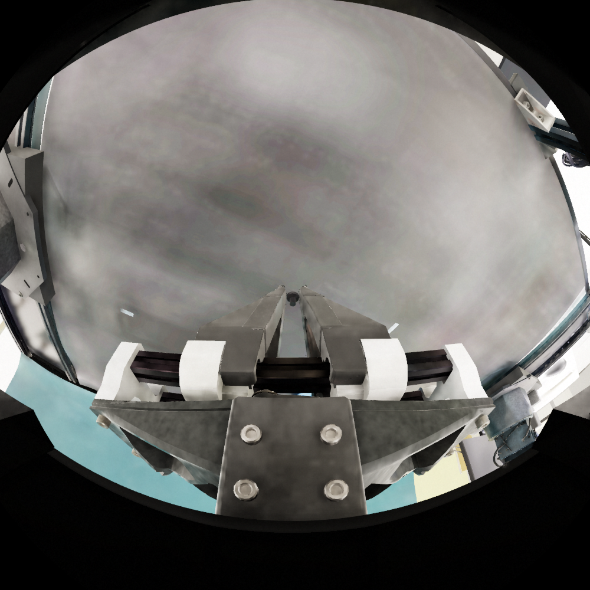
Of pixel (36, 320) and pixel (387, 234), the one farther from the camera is pixel (36, 320).
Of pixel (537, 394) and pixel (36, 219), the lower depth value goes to pixel (36, 219).
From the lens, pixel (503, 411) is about 34.8 cm away.
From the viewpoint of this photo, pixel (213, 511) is 35.4 cm away.
